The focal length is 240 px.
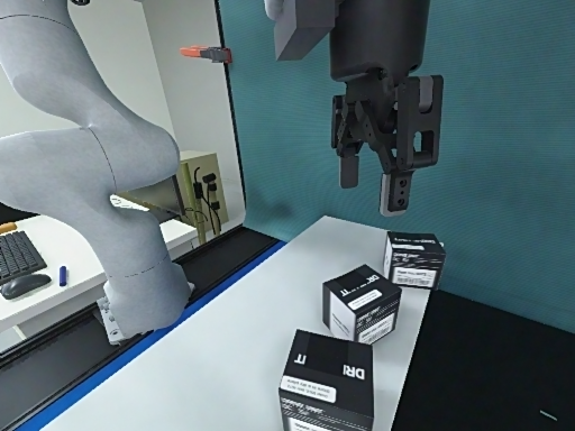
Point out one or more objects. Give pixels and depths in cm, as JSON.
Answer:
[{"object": "mouse", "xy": [37, 281], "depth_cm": 65.6}, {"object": "black box", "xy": [421, 260], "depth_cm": 27.5}]

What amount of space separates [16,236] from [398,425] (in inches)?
54.12

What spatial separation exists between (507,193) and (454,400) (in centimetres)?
33.9

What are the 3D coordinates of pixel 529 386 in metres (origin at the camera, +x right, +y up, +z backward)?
(0.288, -0.204, -0.280)

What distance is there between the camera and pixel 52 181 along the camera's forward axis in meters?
0.312

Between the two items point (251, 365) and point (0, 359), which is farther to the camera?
point (0, 359)

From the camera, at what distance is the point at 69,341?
1.554 ft

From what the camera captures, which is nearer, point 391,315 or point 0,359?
point 391,315

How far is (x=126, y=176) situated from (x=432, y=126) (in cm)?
41.8

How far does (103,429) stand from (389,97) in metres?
0.331

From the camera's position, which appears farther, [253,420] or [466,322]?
[466,322]

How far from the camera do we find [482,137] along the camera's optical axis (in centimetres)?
39.7

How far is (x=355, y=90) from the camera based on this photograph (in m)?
0.218

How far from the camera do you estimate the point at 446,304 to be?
0.398m

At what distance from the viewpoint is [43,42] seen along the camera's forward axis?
0.326 m

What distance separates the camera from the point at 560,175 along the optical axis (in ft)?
1.179

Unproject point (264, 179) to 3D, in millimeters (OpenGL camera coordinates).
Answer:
(-73, 116, -746)

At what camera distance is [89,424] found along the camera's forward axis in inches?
7.20
